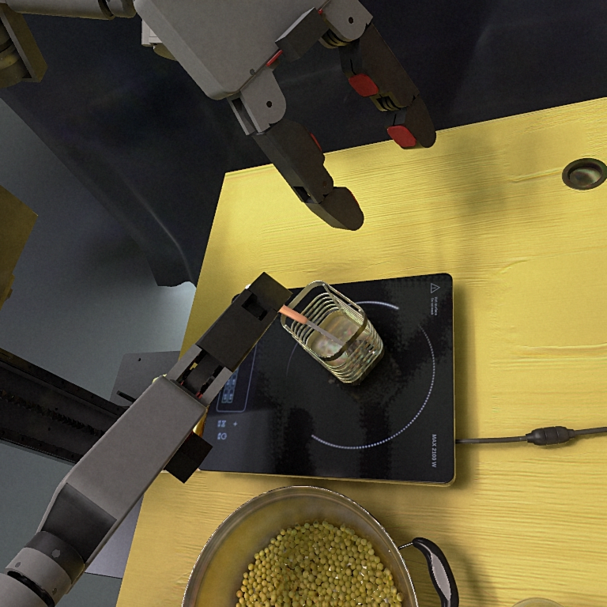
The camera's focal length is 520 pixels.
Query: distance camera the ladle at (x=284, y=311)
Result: 64.2 centimetres.
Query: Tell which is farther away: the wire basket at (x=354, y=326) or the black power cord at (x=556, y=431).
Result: The wire basket.
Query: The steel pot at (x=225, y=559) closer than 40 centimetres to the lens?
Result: No.
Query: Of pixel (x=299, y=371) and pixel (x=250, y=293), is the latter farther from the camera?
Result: No.
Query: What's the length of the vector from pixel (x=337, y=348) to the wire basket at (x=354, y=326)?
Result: 3.8 centimetres.
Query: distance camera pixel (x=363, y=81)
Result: 54.5 centimetres.
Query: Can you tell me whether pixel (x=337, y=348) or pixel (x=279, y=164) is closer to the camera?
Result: Pixel (x=279, y=164).
